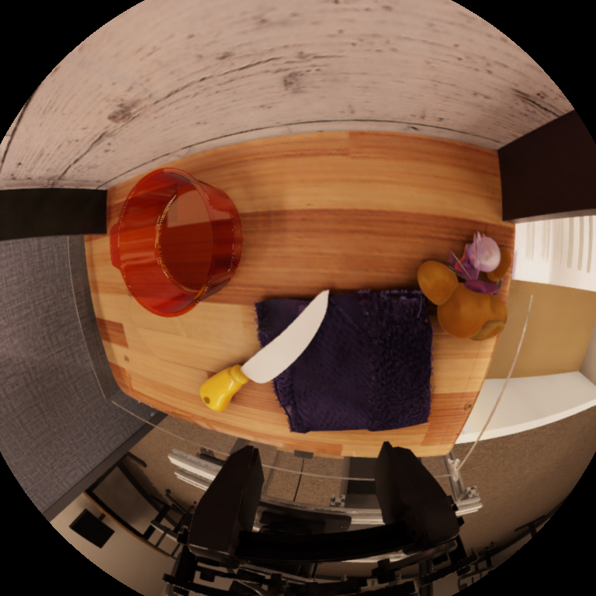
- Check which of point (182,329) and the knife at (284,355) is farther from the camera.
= point (182,329)
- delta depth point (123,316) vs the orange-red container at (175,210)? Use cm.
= 4.5
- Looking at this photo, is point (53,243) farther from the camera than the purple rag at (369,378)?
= yes
